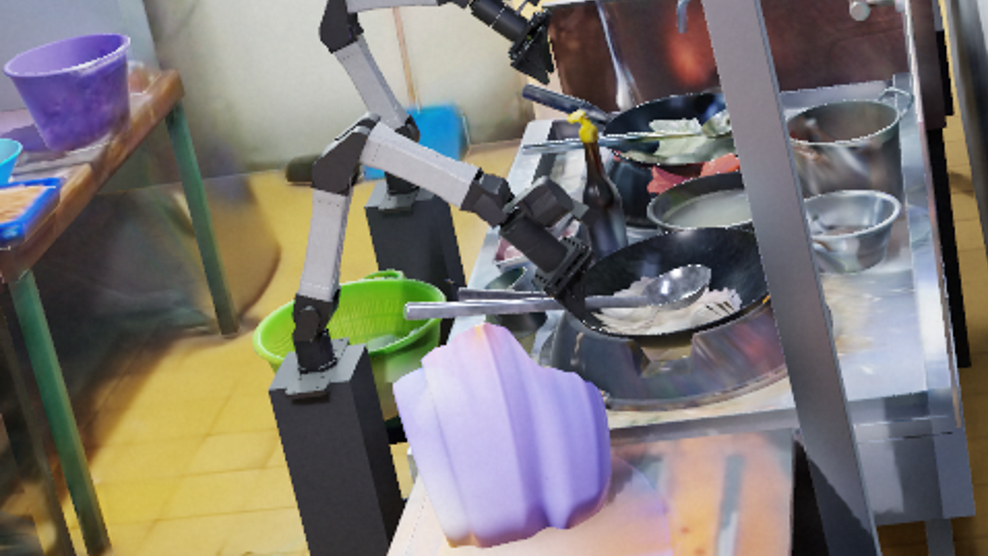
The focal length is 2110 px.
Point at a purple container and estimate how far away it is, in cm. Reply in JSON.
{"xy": [79, 91], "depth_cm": 488.8}
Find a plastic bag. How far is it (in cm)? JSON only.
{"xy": [480, 389], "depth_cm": 277.4}
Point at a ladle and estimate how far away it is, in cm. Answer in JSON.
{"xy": [716, 127], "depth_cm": 428.0}
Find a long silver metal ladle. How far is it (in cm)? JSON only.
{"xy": [666, 294], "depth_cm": 358.4}
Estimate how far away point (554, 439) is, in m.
2.796
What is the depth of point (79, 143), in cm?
495.2
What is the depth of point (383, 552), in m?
3.604
